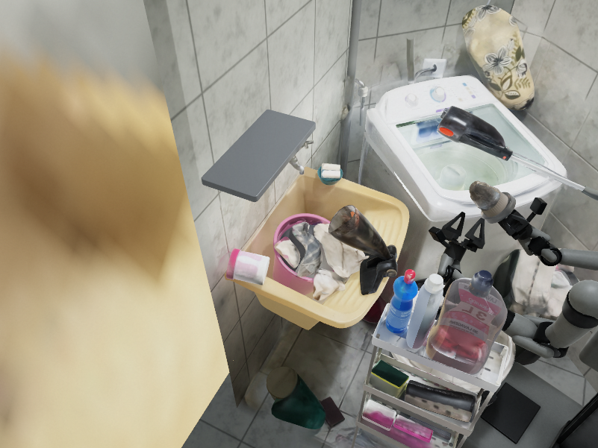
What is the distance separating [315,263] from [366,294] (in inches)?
7.51

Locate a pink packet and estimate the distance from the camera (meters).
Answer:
(403, 423), 1.728 meters

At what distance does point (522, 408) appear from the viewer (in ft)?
6.263

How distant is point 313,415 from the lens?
2.008 meters

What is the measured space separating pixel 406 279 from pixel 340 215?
1.288 feet

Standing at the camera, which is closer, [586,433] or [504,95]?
[586,433]

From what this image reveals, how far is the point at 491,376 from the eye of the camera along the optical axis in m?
1.304

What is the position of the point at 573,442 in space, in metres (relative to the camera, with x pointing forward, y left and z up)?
(1.662, -0.930, -0.741)

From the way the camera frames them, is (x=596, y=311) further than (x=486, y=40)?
No

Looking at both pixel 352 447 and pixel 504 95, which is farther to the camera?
pixel 504 95

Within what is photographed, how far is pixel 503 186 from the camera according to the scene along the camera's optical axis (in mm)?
1746

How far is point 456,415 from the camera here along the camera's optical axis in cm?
147.4

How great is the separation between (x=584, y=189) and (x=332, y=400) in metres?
1.286

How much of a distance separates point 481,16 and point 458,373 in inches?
55.81

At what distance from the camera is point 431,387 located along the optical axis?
1534 mm

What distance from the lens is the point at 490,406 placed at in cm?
191.3

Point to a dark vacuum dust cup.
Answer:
(378,260)

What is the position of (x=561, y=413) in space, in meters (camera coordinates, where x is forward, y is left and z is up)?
(1.902, -1.014, -0.734)

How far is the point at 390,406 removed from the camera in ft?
5.903
